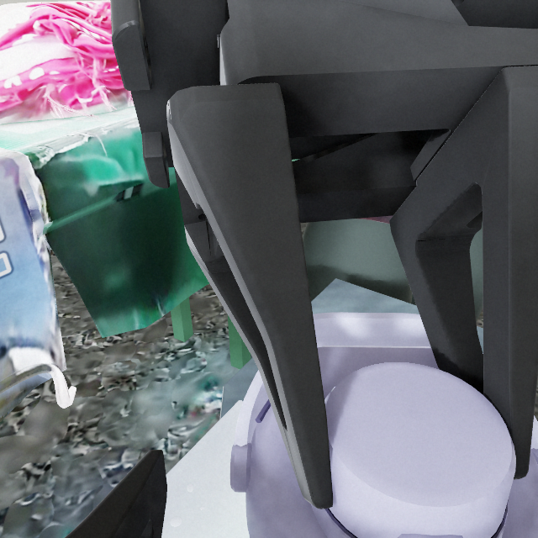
Question: What's the depth to the spot at pixel column 390, row 150?
1: 8 centimetres
2: 14 centimetres
Answer: 2

Question: how to center the jaws on the spot at pixel column 174, row 61? left or right, up or down, how much
1: left by 4 centimetres; down by 9 centimetres
2: right by 4 centimetres; up by 9 centimetres
3: right by 4 centimetres; down by 9 centimetres
4: left by 4 centimetres; up by 9 centimetres
Answer: 4

Question: What does the arm have to do, in the gripper's frame, to bring its fingertips to the spot at pixel column 74, row 25?
1: left by 17 centimetres; down by 10 centimetres; forward by 33 centimetres
2: left by 17 centimetres; up by 10 centimetres; forward by 33 centimetres
3: right by 17 centimetres; up by 10 centimetres; forward by 33 centimetres
4: right by 17 centimetres; down by 10 centimetres; forward by 33 centimetres
Answer: 2

Question: According to the camera on the gripper, do we move up or down to point at the spot at pixel column 390, row 150?
1: up
2: down
Answer: 1

Question: how far do I still have to push forward to be even with the spot at pixel column 174, row 61
1: 6 centimetres
2: 3 centimetres
Answer: 2

